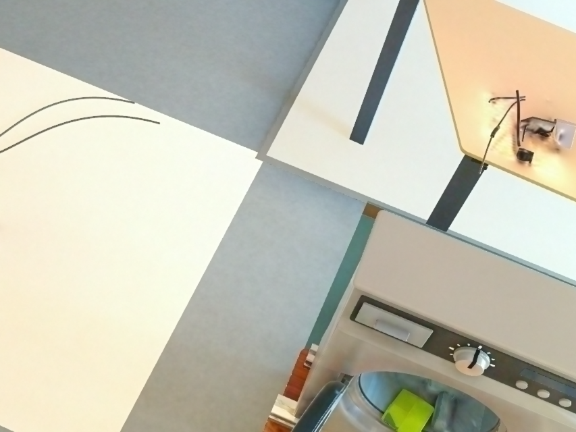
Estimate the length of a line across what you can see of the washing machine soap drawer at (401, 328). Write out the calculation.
Actual span ~ 10.2 cm
Endpoints: (359, 311), (427, 339)
Apparent span = sqrt((427 - 359)**2 + (339 - 311)**2) = 74 px
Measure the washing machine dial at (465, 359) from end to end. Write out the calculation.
Actual span ~ 4.9 cm
Endpoints: (453, 356), (488, 365)
Apparent span = sqrt((488 - 453)**2 + (365 - 356)**2) = 36 px
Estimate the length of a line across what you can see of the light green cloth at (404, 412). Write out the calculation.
Actual span ~ 6.7 cm
Endpoints: (391, 403), (424, 425)
Apparent span = sqrt((424 - 391)**2 + (425 - 403)**2) = 40 px
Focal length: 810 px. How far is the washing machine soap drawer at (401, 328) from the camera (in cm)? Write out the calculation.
Depth = focal length * actual span / apparent span = 810 * 10.2 / 74 = 111.6 cm
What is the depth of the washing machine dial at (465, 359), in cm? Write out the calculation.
Depth = focal length * actual span / apparent span = 810 * 4.9 / 36 = 110.3 cm
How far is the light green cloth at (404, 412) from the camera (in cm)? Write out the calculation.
Depth = focal length * actual span / apparent span = 810 * 6.7 / 40 = 135.7 cm
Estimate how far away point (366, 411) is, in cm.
138.7
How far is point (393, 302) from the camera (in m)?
1.092
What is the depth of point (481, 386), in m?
1.148
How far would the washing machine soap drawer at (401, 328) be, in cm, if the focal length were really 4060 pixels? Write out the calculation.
Depth = focal length * actual span / apparent span = 4060 * 10.2 / 74 = 559.6 cm
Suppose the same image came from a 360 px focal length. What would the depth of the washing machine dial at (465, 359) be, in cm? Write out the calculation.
Depth = focal length * actual span / apparent span = 360 * 4.9 / 36 = 49.0 cm
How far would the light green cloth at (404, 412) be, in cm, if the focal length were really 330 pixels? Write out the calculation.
Depth = focal length * actual span / apparent span = 330 * 6.7 / 40 = 55.3 cm
